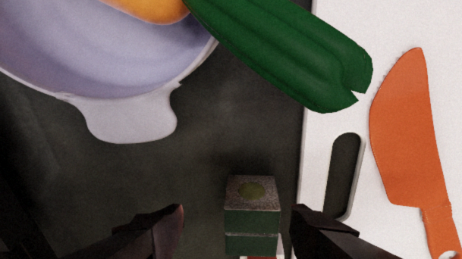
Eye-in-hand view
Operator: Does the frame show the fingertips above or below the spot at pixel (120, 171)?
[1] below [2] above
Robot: 1
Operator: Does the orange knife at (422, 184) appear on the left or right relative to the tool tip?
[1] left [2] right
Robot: 2
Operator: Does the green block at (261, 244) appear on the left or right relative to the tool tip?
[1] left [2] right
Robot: 2
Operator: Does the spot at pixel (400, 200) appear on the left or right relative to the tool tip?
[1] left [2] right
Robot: 2
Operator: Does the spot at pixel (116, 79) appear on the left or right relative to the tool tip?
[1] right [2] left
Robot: 2
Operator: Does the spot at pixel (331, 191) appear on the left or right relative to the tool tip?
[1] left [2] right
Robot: 2
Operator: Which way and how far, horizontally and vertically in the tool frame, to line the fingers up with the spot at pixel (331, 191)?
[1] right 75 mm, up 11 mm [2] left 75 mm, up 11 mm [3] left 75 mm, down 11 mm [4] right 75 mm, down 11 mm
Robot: 4
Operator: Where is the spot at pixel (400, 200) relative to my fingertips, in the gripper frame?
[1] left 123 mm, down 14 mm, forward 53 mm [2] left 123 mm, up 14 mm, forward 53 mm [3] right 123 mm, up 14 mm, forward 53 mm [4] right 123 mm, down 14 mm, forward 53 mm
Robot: 4
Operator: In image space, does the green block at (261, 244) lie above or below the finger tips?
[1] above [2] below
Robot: 2
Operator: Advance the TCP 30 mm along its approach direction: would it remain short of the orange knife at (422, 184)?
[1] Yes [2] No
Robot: 1
